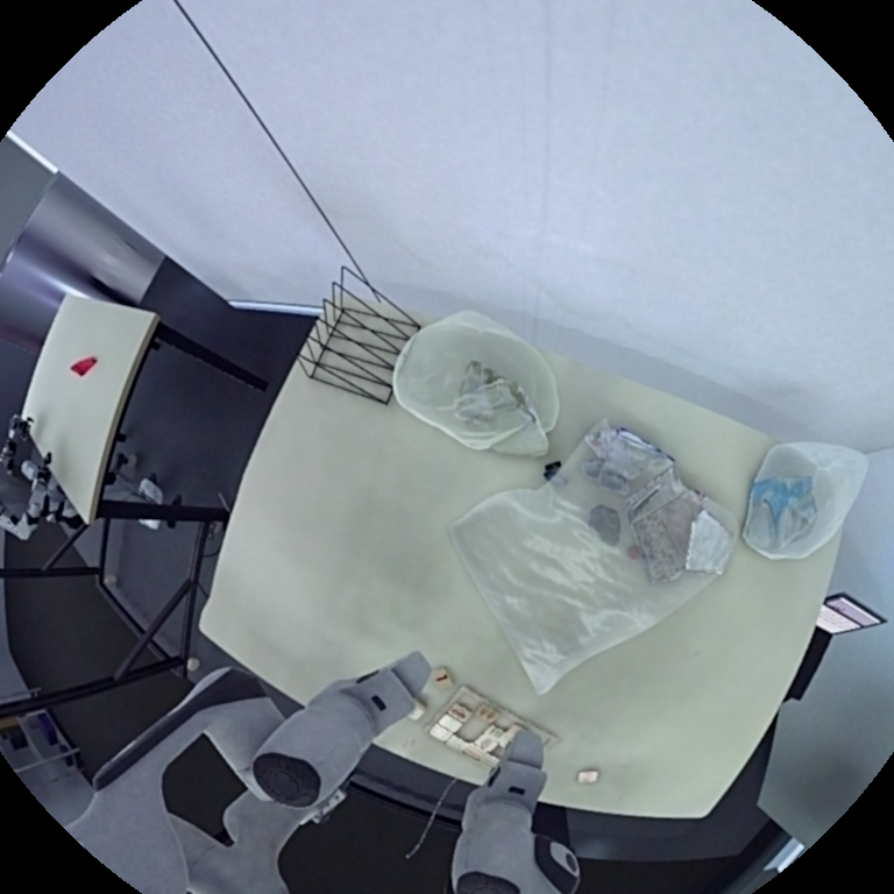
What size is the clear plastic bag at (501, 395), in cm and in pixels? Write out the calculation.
Actual span ≈ 26.8 cm
Opposite edges: (408, 341), (553, 425)
Span in pixels = √((553 - 408)² + (425 - 341)²) = 168 px
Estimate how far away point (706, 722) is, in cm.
44.1
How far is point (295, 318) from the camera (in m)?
1.632
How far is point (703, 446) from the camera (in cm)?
53.7
